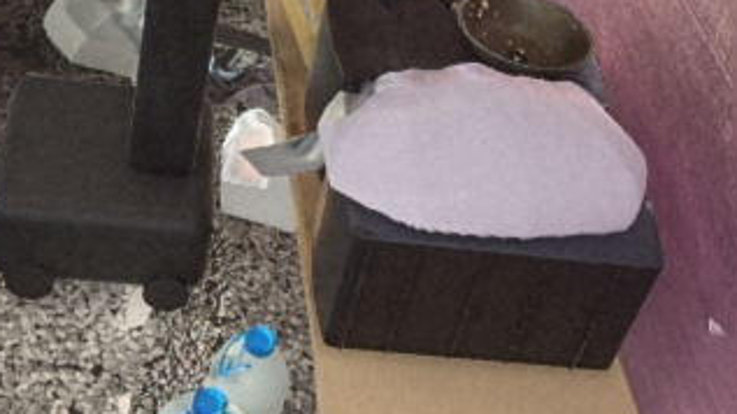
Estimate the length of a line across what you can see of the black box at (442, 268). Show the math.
True span: about 52.5 cm
Edge pixels: (311, 261), (655, 281)
Span in pixels = sqrt((655 - 311)^2 + (281 - 261)^2) = 345 px
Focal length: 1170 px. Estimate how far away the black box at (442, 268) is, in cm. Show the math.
Distance from the camera = focal length * true span / span in pixels = 1170 * 52.5 / 345 = 178.0 cm
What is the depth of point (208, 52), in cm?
225.7
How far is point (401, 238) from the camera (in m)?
1.677
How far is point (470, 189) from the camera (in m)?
1.699
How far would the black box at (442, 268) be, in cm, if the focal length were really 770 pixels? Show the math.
Distance from the camera = focal length * true span / span in pixels = 770 * 52.5 / 345 = 117.2 cm
